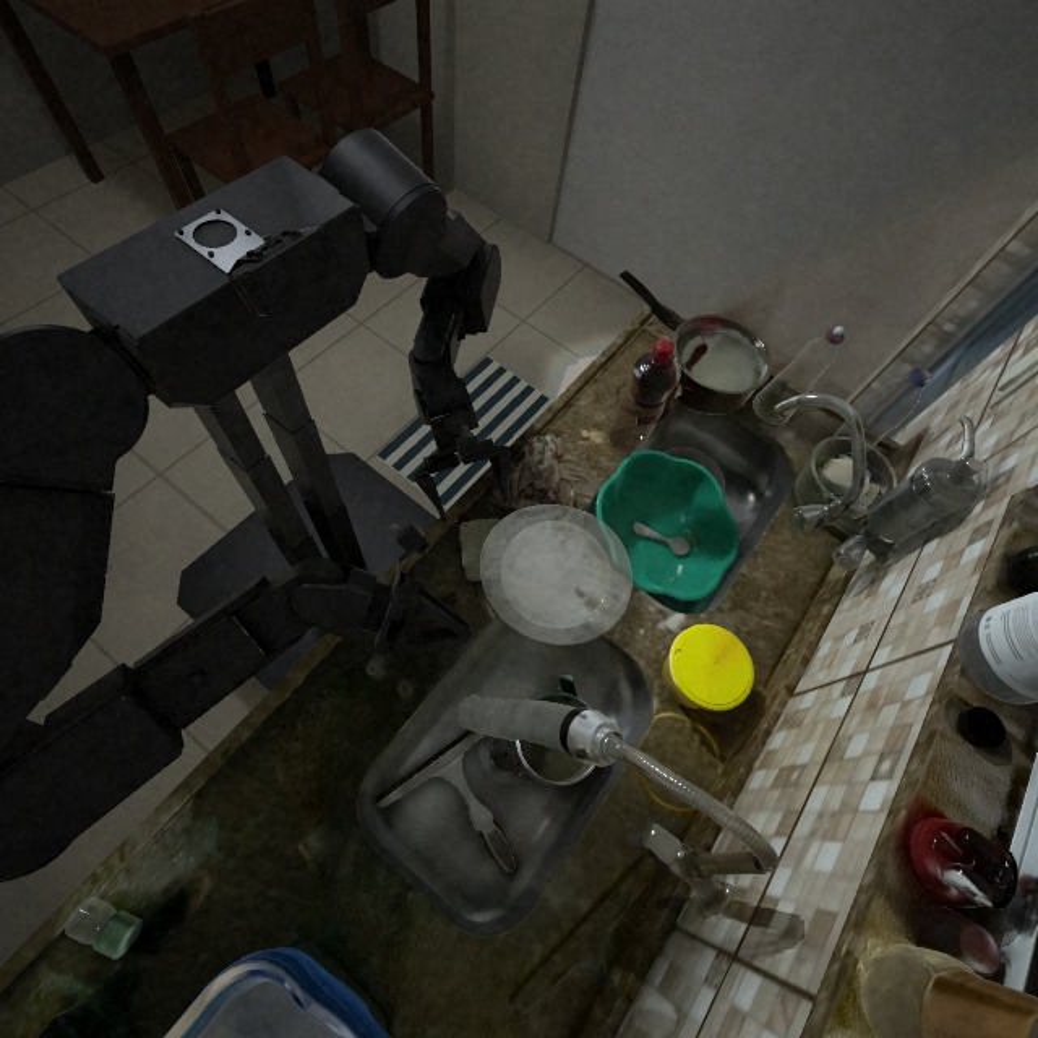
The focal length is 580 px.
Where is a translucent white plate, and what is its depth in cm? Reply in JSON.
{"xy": [576, 570], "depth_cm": 88.3}
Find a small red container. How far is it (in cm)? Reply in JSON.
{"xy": [954, 858], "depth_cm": 40.4}
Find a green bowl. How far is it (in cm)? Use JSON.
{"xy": [714, 545], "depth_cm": 107.0}
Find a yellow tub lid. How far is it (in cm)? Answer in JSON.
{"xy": [714, 681], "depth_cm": 77.9}
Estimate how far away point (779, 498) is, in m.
1.074
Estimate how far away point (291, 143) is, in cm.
196.9
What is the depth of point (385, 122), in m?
2.093
